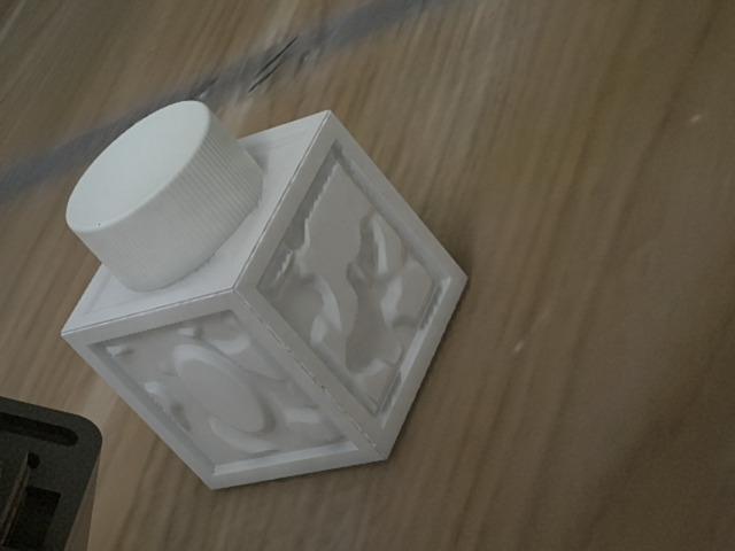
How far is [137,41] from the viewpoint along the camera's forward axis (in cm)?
69.4

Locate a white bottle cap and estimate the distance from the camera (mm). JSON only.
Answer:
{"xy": [192, 173], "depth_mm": 411}

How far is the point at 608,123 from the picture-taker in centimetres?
46.9

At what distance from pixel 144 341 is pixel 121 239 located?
0.025 metres

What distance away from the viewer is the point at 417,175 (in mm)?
507

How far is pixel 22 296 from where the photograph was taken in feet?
1.970

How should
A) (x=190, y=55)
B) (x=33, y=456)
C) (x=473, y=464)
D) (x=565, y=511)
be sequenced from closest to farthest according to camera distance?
(x=33, y=456) → (x=565, y=511) → (x=473, y=464) → (x=190, y=55)

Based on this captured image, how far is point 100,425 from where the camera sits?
51.4cm

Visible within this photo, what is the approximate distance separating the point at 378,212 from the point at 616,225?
0.050m

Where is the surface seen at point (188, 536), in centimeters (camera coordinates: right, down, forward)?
(-3.8, 5.6, 45.2)

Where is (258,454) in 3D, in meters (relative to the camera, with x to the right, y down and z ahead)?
(-0.023, 0.038, 0.443)

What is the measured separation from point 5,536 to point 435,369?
176 millimetres

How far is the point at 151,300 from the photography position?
1.373 ft

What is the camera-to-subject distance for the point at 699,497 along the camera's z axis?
36.0cm

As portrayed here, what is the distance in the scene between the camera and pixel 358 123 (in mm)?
547

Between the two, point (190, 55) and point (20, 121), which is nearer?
point (190, 55)

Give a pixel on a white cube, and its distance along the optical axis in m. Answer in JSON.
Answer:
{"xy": [373, 299], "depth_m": 0.434}

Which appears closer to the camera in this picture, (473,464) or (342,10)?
(473,464)

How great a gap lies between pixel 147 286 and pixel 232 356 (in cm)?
2.3
